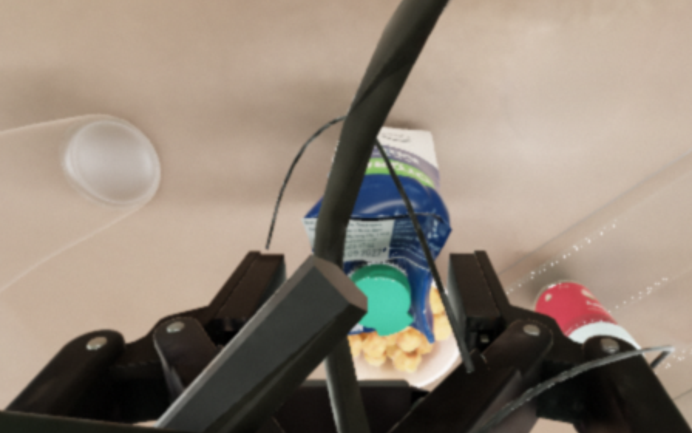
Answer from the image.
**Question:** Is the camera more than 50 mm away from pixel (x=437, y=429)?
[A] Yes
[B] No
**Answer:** [A] Yes

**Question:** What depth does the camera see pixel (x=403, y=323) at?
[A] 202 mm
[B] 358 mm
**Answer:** [A] 202 mm

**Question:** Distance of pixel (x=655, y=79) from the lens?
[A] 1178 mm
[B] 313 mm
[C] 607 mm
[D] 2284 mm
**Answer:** [B] 313 mm

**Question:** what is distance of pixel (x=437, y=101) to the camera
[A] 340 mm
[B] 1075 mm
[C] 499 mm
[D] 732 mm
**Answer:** [A] 340 mm

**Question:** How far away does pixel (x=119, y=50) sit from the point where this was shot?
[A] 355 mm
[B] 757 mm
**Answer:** [A] 355 mm

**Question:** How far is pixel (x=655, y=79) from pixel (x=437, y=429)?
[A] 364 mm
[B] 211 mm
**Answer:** [A] 364 mm

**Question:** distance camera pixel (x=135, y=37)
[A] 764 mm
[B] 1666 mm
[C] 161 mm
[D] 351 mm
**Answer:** [D] 351 mm

